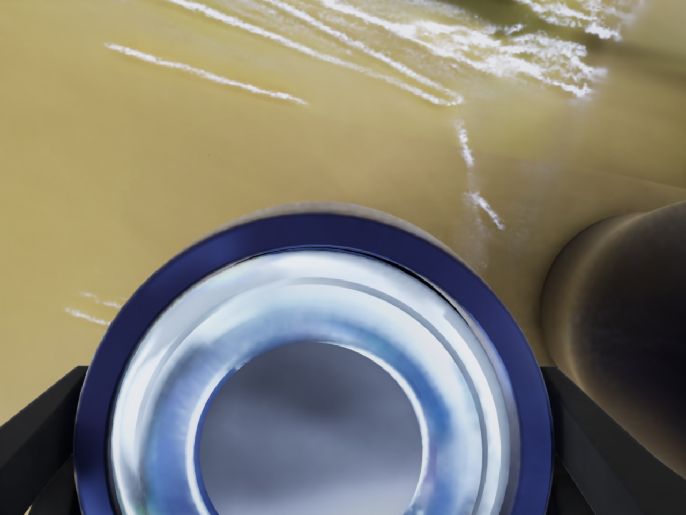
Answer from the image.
Depth to point column 459, row 381, please. Give it in m.

0.112 meters

How far is point column 612, row 476 from where the picture was taken, in m?

0.099 meters

i need the depth for point column 181, row 286
Give it in m.

0.113 meters

Measure point column 459, row 381 to point column 77, row 414, straight line. Give it in m.

0.056 meters

